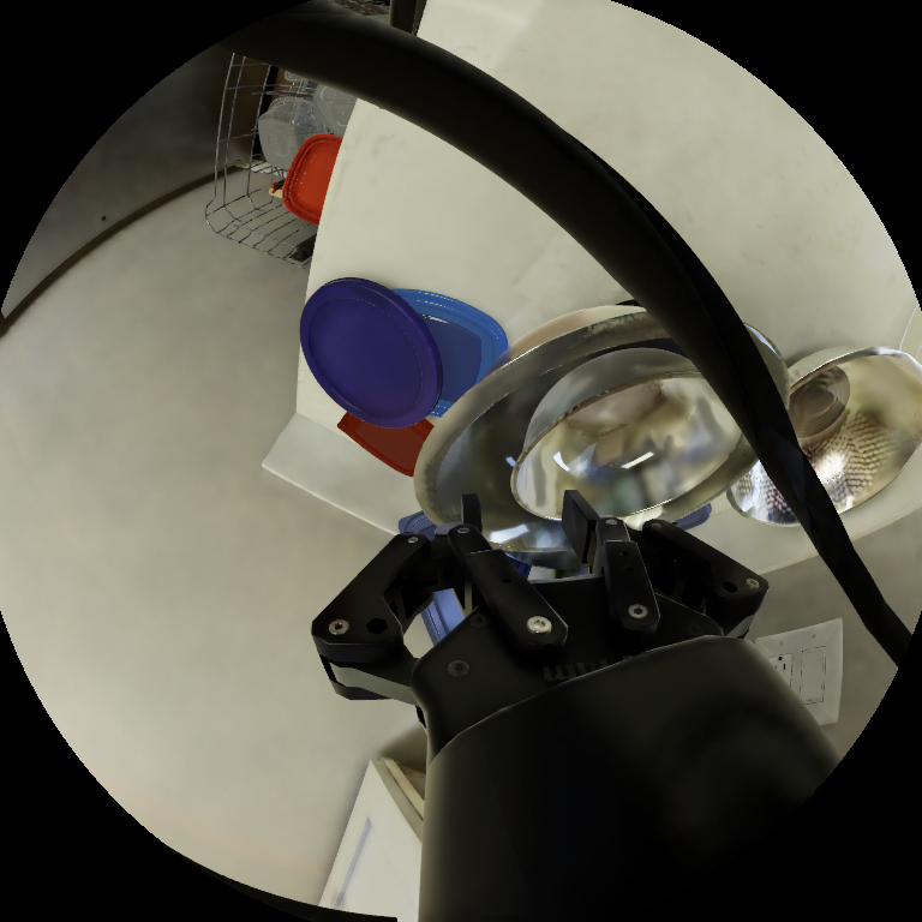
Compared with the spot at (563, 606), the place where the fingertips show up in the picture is higher.
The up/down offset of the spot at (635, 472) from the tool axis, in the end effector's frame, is 0.026 m down.
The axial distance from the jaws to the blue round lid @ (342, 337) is 0.195 m.
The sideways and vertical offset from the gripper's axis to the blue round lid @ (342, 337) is 0.157 m left and 0.105 m up.
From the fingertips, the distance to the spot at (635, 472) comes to 0.198 m.
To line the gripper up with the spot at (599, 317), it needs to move 0.042 m right.
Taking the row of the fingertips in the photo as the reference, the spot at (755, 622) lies below it.
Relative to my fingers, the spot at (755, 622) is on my right.
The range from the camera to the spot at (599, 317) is 0.153 m.
